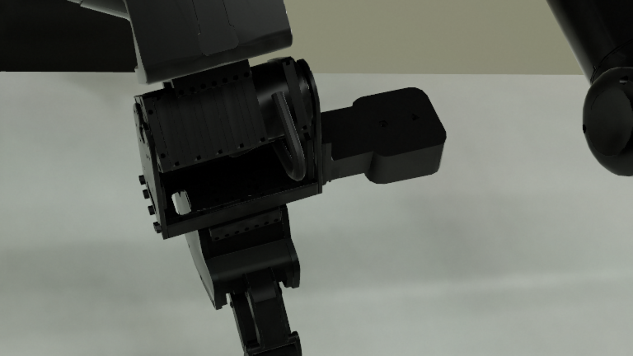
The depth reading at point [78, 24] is one hundred twenty-three centimetres.
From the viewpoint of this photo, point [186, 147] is seventy-seven centimetres away.
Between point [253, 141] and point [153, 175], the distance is six centimetres.
